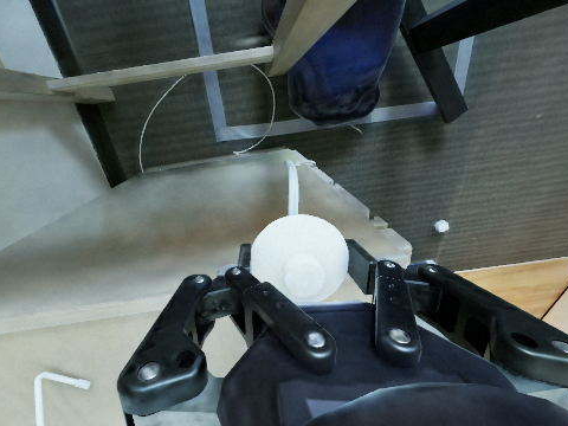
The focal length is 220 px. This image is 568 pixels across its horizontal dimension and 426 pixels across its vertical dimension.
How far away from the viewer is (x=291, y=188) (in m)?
0.151

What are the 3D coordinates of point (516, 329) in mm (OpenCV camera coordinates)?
(76, 39, 83)

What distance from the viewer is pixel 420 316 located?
4.83 inches

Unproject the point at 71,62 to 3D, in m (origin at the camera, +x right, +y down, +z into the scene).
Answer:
(-0.669, -0.467, 0.630)

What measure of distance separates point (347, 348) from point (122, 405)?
0.067m

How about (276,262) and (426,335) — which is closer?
(426,335)

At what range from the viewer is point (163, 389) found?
5.6cm

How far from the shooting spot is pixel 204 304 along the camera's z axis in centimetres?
10.3

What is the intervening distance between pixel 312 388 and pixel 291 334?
0.014m

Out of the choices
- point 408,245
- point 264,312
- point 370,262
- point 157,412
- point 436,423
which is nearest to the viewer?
point 436,423

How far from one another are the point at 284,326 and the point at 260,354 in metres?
0.011

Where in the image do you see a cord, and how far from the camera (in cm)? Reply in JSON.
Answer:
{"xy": [295, 195], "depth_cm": 15.0}

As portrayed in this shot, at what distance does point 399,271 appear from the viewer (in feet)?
0.388

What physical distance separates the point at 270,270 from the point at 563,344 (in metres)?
0.117

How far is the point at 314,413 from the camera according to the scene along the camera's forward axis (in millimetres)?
55

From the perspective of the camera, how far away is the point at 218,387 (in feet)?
0.213

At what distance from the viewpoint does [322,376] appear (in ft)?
0.211

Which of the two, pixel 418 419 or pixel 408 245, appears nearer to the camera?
pixel 418 419
